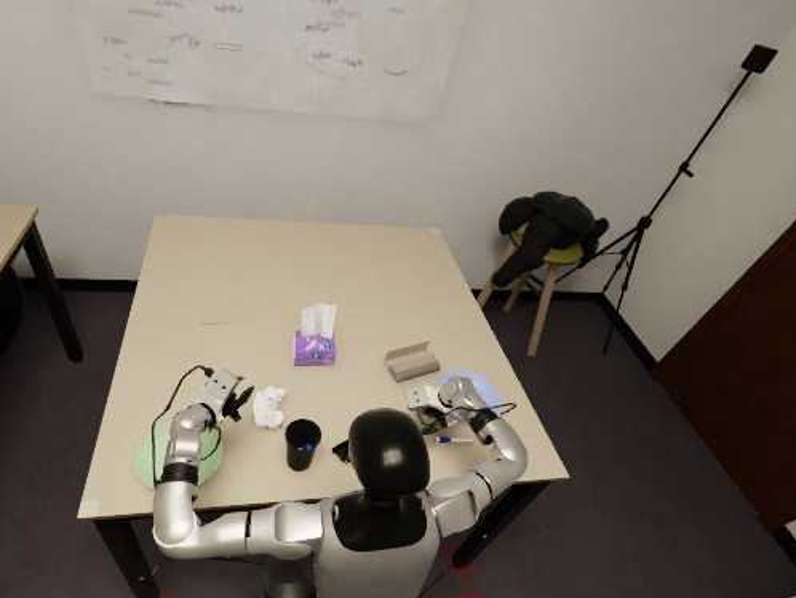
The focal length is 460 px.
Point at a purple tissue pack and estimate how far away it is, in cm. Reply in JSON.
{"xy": [320, 333], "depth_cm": 134.1}
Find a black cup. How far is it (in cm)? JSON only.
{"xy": [296, 434], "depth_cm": 109.6}
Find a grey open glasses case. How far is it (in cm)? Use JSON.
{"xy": [416, 370], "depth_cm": 136.2}
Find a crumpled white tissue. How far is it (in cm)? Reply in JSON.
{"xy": [266, 403], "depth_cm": 116.7}
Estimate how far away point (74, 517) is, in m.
1.672
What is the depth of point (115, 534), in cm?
106.4
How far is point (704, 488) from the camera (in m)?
2.247
